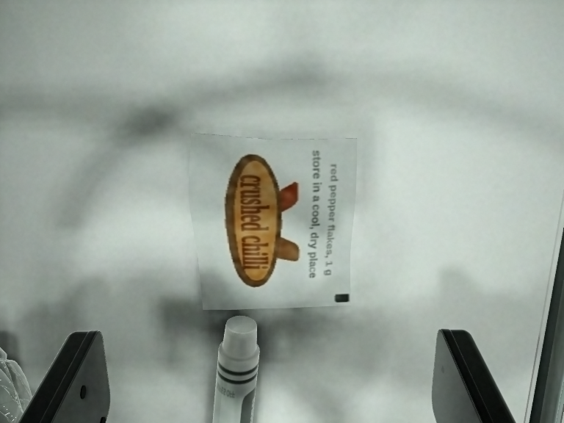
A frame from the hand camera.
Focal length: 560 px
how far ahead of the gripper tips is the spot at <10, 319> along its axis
Roughly 2.2 inches.
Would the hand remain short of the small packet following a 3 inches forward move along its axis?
No.
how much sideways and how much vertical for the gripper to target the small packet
Right: 0.3 inches / up: 0.6 inches.
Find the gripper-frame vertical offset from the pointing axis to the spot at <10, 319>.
Down: 1.2 inches.
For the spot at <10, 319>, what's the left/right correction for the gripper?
Left: 3.6 inches.
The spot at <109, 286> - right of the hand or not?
No.
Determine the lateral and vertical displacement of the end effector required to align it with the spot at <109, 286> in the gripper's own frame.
Left: 2.2 inches / down: 0.7 inches.
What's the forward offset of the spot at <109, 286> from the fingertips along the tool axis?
Roughly 2.2 inches.
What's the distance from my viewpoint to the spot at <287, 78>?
Roughly 6.3 inches.
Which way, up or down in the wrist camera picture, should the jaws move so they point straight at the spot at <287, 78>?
Up.
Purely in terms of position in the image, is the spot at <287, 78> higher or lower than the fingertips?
Higher.
